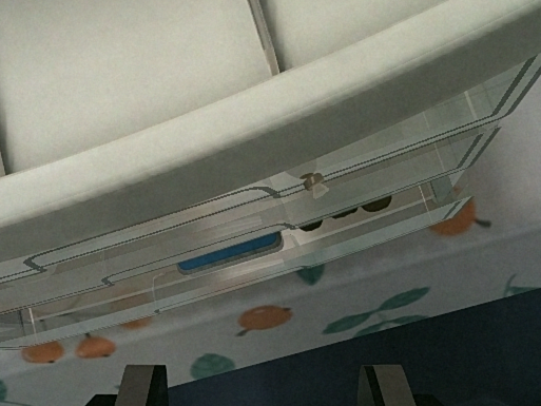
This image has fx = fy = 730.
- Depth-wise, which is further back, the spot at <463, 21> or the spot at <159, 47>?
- The spot at <159, 47>.
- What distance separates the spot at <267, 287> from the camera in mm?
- Around 339 mm.
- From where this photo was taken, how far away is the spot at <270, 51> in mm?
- Around 130 mm.
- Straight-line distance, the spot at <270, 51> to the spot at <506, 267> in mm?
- Around 269 mm.
